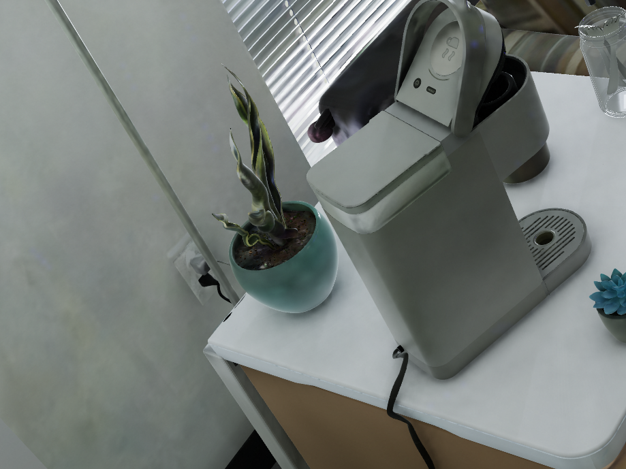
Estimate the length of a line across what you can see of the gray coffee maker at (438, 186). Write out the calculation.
Physical span ~ 26.8 cm
Endpoints: (339, 240), (549, 128)
Span in pixels = sqrt((549 - 339)**2 + (240 - 128)**2) = 238 px
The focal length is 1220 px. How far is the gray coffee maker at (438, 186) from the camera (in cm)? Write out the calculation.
Distance from the camera = focal length * physical span / span in pixels = 1220 * 26.8 / 238 = 137.4 cm
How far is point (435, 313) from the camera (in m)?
1.387
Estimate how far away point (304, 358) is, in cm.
157.3
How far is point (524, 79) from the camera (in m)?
1.367
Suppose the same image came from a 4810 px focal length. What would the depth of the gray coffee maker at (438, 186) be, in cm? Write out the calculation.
Distance from the camera = focal length * physical span / span in pixels = 4810 * 26.8 / 238 = 541.6 cm
